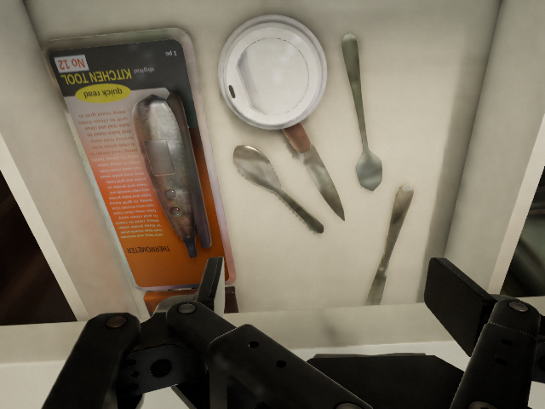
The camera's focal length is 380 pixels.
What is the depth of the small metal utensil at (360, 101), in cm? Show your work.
Real span ≈ 15.0 cm
Endpoints: (353, 35), (371, 190)
Apparent span = √((371 - 353)² + (190 - 35)²) = 156 px
Distance from the camera = focal length × real span / apparent span = 380 × 15.0 / 156 = 36.5 cm
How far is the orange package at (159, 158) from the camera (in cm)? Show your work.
Real span ≈ 12.8 cm
Endpoints: (87, 172), (212, 148)
Apparent span = √((212 - 87)² + (172 - 148)²) = 127 px
Distance from the camera = focal length × real span / apparent span = 380 × 12.8 / 127 = 38.3 cm
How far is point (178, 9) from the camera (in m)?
0.30
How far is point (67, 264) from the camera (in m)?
0.34
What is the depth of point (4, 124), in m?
0.27
